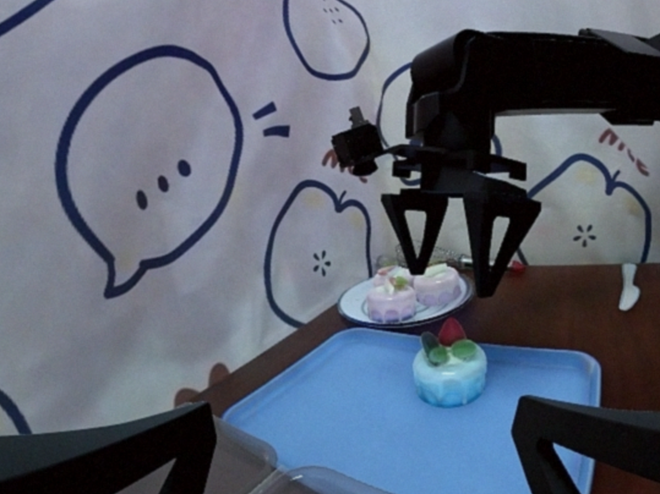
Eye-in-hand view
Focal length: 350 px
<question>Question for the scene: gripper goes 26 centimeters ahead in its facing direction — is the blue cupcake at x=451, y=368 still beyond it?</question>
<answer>no</answer>
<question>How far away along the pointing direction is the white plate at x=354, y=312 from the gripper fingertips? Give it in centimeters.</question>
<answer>39.3</answer>
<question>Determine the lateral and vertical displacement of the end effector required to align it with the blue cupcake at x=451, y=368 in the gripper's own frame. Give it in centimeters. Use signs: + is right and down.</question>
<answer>8.3, 7.8</answer>
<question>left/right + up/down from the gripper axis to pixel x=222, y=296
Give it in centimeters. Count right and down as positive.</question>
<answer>-15.7, 5.9</answer>
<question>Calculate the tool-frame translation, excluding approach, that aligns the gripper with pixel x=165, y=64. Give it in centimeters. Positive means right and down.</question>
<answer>-18.3, -20.0</answer>
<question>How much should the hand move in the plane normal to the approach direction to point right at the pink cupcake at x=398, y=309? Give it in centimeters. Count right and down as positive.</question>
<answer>6.4, 8.0</answer>
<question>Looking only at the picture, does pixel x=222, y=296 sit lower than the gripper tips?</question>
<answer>no</answer>
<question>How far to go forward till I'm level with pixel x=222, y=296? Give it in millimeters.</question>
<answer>318</answer>
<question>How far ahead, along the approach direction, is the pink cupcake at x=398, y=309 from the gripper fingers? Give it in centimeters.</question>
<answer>33.9</answer>
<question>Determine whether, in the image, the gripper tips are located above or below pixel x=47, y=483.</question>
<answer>above</answer>
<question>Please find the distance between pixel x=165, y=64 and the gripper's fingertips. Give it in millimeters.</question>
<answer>351</answer>
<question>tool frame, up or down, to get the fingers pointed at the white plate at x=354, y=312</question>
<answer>down</answer>
